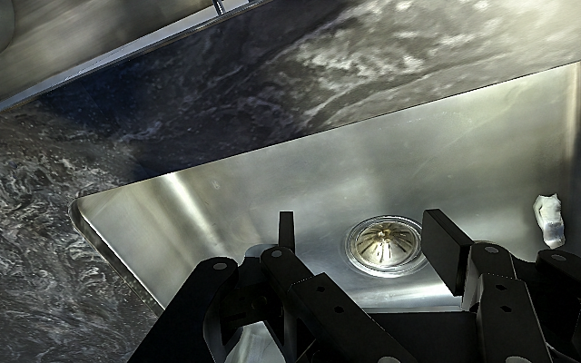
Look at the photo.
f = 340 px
fingertips—the sink strainer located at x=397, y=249 distance? Report lengths in centimetres. Answer in JSON. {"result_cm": 38.1}
Tell me whether pixel x=427, y=115 or the white scrap is closer to the end effector's fingertips. Answer in JSON. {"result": "pixel x=427, y=115"}
Pixel x=543, y=53 and pixel x=37, y=173, which one is more close to the robot fingers? Answer in JSON. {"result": "pixel x=543, y=53"}
